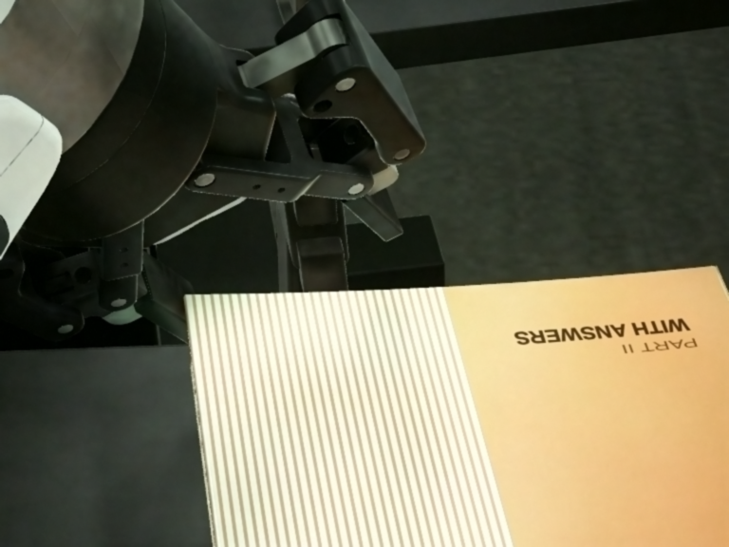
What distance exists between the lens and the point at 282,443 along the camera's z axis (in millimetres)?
575

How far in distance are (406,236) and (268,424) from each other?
1.117m

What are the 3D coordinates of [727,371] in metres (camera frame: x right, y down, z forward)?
(0.117, 0.032, 0.611)

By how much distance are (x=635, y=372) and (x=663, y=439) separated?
0.029 metres

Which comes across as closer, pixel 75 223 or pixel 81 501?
pixel 75 223

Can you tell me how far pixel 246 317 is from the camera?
2.016ft

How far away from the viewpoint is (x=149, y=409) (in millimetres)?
664

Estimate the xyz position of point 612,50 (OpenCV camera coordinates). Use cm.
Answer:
(26.9, -24.1, 205.7)

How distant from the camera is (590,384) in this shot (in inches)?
23.81

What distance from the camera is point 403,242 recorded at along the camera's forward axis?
1686 millimetres

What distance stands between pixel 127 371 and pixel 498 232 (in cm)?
118.3

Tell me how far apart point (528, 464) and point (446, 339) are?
58mm

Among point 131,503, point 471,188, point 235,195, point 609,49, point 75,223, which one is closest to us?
point 75,223

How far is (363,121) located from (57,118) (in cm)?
12.2

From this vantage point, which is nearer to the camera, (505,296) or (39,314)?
(39,314)

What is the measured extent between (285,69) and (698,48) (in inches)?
62.63

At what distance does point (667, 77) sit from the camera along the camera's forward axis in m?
2.021

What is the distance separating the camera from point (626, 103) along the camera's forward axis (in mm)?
1987

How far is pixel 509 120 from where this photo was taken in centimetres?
196.8

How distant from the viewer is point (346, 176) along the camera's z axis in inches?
22.28

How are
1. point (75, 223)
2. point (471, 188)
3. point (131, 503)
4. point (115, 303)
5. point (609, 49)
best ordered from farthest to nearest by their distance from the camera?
point (609, 49)
point (471, 188)
point (131, 503)
point (115, 303)
point (75, 223)

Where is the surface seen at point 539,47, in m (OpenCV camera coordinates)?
(0.066, -0.085, 0.717)

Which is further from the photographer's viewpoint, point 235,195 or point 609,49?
point 609,49
